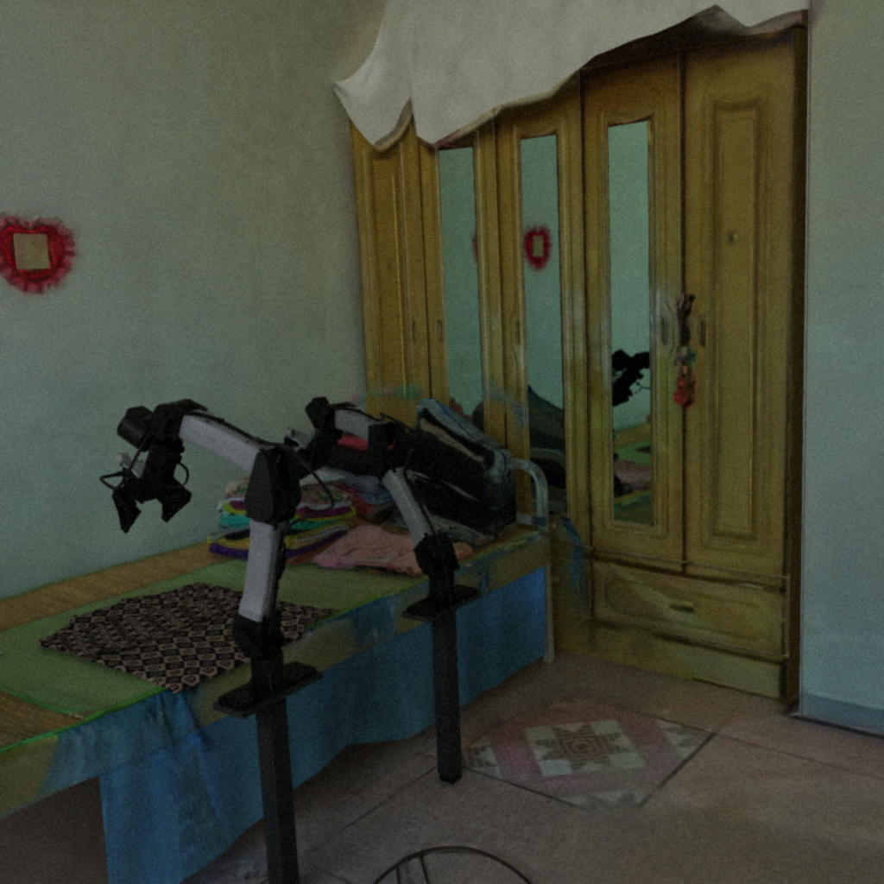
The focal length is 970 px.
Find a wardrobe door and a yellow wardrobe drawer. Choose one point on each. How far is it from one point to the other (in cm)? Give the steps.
Wardrobe door: pixel (642, 501), depth ≈ 286.1 cm
Yellow wardrobe drawer: pixel (763, 628), depth ≈ 270.7 cm
Offset across the image ≈ 46.0 cm
Depth offset = 286.1 − 270.7 = 15.4 cm
Straight-line distance = √(offset across the image² + depth offset²) = √(46.0² + 15.4²) = 48.5 cm
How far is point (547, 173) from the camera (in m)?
2.885
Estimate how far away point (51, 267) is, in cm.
253.0
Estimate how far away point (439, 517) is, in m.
2.899
